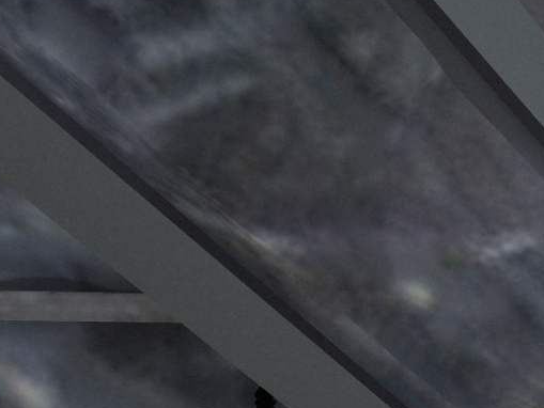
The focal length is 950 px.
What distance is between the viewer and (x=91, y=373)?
0.441 feet

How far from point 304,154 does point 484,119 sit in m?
0.027

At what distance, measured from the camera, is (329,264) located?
135 millimetres

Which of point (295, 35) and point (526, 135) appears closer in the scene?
point (295, 35)

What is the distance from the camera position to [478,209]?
0.138m

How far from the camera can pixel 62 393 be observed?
135 mm

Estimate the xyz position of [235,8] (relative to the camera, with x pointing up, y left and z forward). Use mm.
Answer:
(24, 5, 118)

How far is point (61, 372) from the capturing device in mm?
133

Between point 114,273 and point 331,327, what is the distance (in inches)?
1.51

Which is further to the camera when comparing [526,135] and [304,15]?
[526,135]

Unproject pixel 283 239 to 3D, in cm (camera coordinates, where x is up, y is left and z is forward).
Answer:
(-0.5, -0.2, 13.2)

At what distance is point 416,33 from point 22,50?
0.050 metres

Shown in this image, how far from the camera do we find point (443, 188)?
13.7 cm

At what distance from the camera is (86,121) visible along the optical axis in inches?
5.14

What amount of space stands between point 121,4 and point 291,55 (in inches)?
0.88

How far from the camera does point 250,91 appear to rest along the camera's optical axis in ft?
0.406

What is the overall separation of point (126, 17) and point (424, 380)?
0.242 feet

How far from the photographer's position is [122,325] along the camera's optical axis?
13.3 centimetres

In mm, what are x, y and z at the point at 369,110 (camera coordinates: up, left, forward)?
(13, -13, 130)
